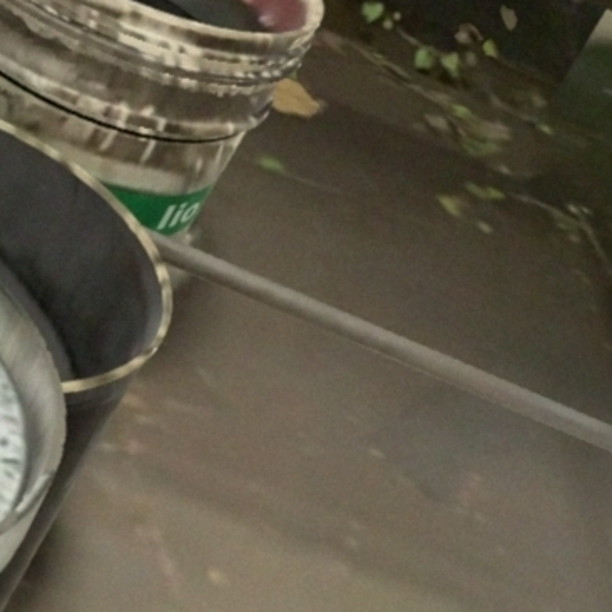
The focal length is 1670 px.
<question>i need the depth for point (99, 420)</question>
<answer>38.3 inches</answer>
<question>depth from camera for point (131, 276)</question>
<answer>42.6 inches</answer>
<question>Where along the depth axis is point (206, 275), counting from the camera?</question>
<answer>46.8 inches</answer>
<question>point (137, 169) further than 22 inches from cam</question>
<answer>Yes</answer>
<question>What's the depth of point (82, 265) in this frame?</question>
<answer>43.9 inches</answer>
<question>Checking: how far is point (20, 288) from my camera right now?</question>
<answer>45.2 inches</answer>
